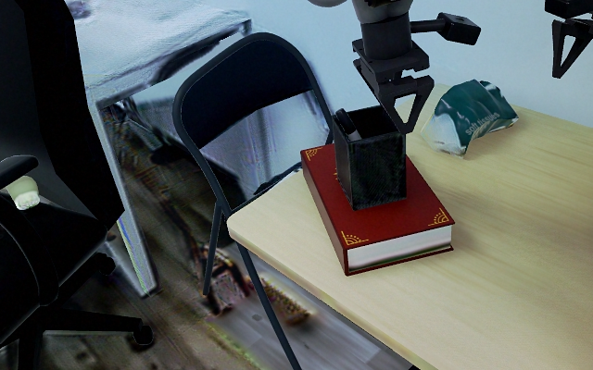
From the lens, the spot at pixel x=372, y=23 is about sixty-six centimetres away.
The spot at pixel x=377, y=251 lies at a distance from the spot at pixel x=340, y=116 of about twenty-one centimetres.
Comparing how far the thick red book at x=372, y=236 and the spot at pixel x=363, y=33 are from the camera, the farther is the thick red book at x=372, y=236.
